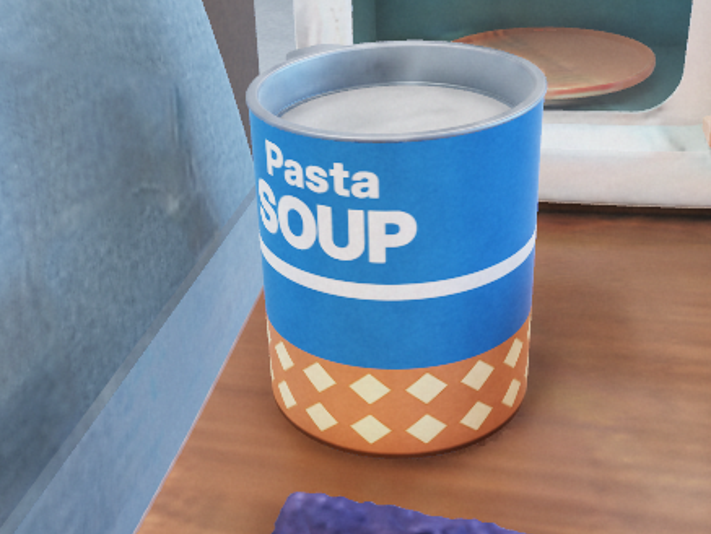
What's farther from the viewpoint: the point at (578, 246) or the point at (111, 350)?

the point at (111, 350)

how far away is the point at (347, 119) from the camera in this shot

approx. 23.5 centimetres

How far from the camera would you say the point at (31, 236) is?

approx. 33.5 centimetres

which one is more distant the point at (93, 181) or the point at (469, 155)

the point at (93, 181)

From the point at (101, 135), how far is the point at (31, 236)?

approx. 6.7 centimetres

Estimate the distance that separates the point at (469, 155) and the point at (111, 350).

approx. 22.7 centimetres

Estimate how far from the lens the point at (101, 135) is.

approx. 38.8 centimetres

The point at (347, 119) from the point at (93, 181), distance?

approx. 17.5 centimetres

